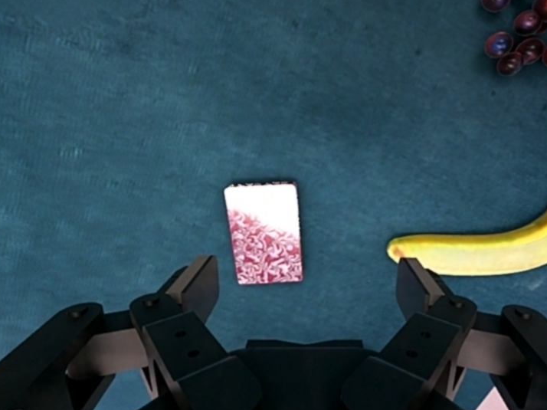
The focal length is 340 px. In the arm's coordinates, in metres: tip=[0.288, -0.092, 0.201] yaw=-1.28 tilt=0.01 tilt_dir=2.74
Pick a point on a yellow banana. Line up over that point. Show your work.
Yellow banana: pixel (540, 250)
Going straight down, the gripper lands at: (312, 198)
Gap right in the picture: about 0.194 m
Gap up in the picture: about -0.032 m
Picture right, in the arm's axes = (cos(yaw), sin(yaw)) = (cos(-1.28), sin(-1.28)) = (0.287, -0.958)
Picture up, in the arm's axes = (-sin(yaw), cos(yaw)) = (0.958, 0.287)
Move = gap right * picture right + gap up * picture up = 0.194 * (0.287, -0.958) + (-0.032) * (0.958, 0.287) = (0.025, -0.195) m
Target = tip + move = (0.288, -0.092) + (0.025, -0.195) = (0.313, -0.287) m
Length of the move = sqrt(0.025^2 + (-0.195)^2) = 0.197 m
Lined up before the move (within 0.02 m)? 0.197 >= 0.02, so no
